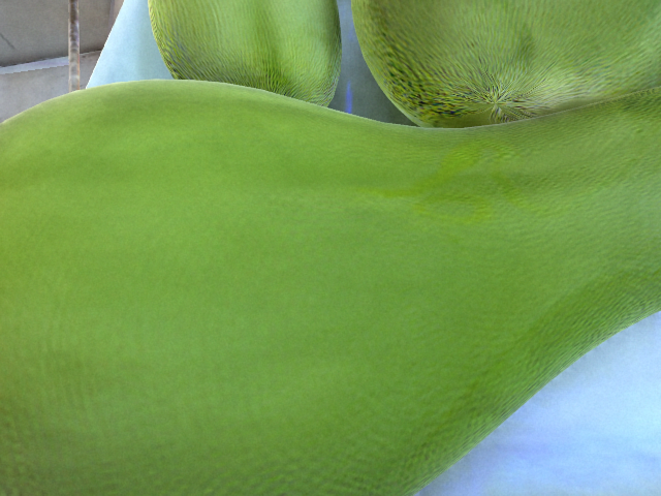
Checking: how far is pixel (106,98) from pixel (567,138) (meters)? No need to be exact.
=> About 0.06 m apart.
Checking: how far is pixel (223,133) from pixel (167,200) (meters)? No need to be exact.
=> About 0.01 m apart.
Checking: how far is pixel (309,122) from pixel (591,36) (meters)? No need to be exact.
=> About 0.04 m apart.
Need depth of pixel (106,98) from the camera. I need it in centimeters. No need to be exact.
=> 7 cm, roughly.
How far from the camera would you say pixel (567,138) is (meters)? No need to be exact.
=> I'd say 0.07 m.
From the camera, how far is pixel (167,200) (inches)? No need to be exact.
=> Close to 2 in.
